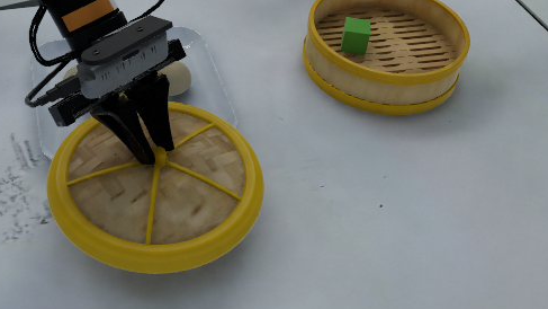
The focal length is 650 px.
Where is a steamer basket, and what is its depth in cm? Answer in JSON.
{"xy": [431, 32], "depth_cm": 91.1}
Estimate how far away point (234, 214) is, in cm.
62.1
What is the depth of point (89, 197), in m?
0.61
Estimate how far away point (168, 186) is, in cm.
62.0
